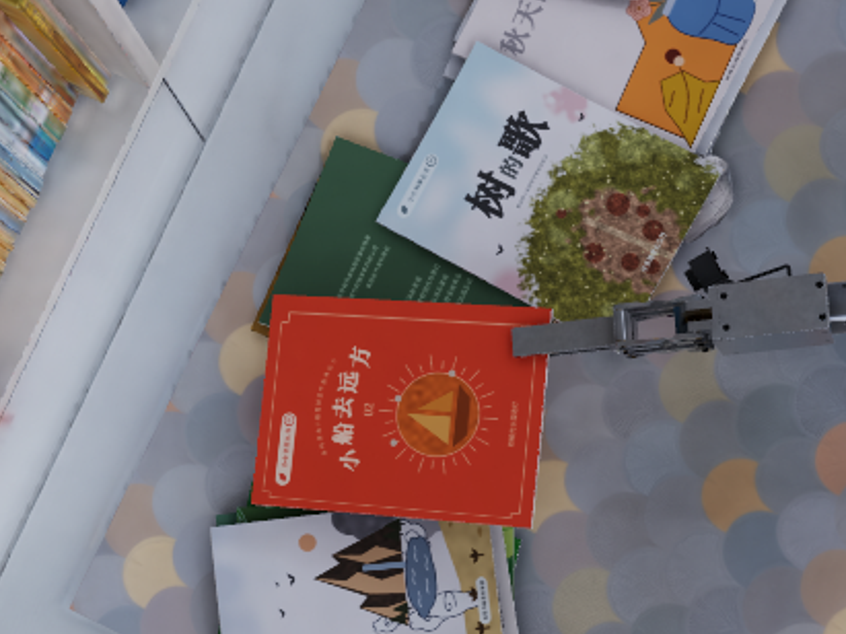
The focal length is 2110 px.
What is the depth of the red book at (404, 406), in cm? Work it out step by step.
True size ≈ 21.9 cm
Opposite edges: (263, 394), (543, 418)
Size in pixels = sqrt((543 - 263)^2 + (418 - 394)^2) = 281 px
Distance = focal length * true size / size in pixels = 2110 * 21.9 / 281 = 164.4 cm
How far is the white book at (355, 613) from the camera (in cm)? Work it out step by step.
True size ≈ 22.1 cm
Opposite edges: (220, 628), (497, 599)
Size in pixels = sqrt((497 - 220)^2 + (628 - 599)^2) = 279 px
Distance = focal length * true size / size in pixels = 2110 * 22.1 / 279 = 167.1 cm
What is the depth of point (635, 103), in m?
1.664
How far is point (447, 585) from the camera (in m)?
1.648
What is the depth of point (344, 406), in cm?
162.4
